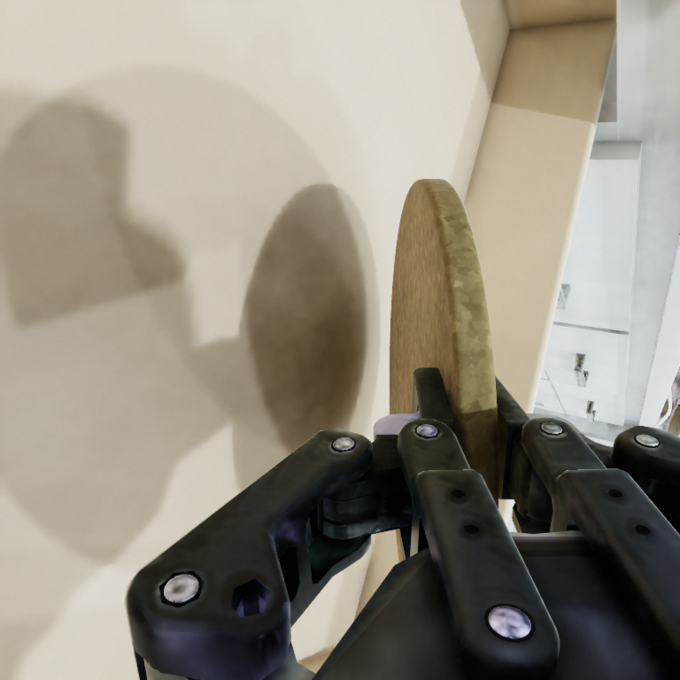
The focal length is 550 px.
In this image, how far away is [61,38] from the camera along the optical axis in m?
0.14

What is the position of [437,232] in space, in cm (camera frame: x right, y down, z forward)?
(2.9, -3.2, 16.2)

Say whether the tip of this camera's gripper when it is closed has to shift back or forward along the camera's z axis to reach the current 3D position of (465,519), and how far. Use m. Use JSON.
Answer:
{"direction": "back", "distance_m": 0.082}

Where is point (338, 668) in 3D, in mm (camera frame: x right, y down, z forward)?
(0, 43, 71)

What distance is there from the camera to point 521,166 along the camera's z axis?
422mm

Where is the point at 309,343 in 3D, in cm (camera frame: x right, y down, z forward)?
(-1.5, 0.2, 27.1)

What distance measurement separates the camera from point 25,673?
16.5 cm

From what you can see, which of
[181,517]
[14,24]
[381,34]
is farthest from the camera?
[381,34]

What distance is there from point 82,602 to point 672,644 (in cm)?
17.4

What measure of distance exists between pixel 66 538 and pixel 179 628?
0.12 meters

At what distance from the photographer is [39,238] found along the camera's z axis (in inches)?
5.78

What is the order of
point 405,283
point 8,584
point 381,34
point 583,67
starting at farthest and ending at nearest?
point 583,67 > point 381,34 > point 405,283 > point 8,584

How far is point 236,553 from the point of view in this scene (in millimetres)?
87

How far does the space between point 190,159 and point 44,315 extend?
0.07m

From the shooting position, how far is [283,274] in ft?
0.80

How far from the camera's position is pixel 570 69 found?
16.81 inches

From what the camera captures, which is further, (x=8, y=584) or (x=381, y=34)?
(x=381, y=34)

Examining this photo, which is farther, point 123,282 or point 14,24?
point 123,282

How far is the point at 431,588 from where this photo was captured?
84 millimetres

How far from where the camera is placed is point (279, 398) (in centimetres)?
25.7

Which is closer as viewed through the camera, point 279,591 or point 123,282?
point 279,591

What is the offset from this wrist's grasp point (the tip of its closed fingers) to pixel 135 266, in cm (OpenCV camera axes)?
(-9.9, -4.1, 0.6)

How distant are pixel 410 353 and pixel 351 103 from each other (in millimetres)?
131

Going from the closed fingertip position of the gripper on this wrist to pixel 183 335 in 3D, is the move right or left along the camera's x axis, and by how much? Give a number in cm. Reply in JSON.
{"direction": "left", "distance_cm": 9.0}

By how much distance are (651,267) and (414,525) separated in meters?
0.66

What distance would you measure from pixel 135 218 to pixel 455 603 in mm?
147

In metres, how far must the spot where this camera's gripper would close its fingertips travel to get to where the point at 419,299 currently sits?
0.04
